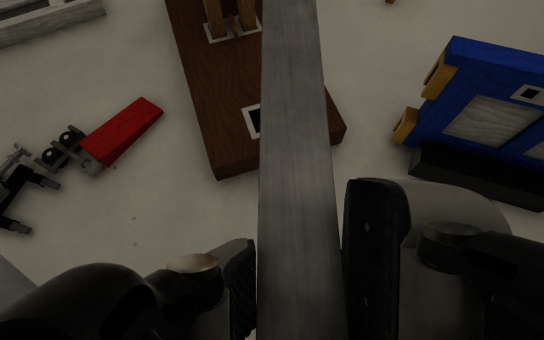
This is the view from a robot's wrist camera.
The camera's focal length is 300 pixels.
The wedge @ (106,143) within 9 centimetres of the fingers' ends? Yes or no?

no

Determine the left-right offset of the wooden post @ (216,12) from the fingertips. I need it in cm. No need to be exact.

left 6

What direction, left or right, puts the gripper in line with the door @ (500,95)?

right

Would the gripper have to move left or right to meet the grey wheeled toy @ (4,193)?

left

How far does the arm still need to advance before the fingertips are even with the grey wheeled toy @ (4,193), in cm? No need to be exact. Leave out the unit.

13

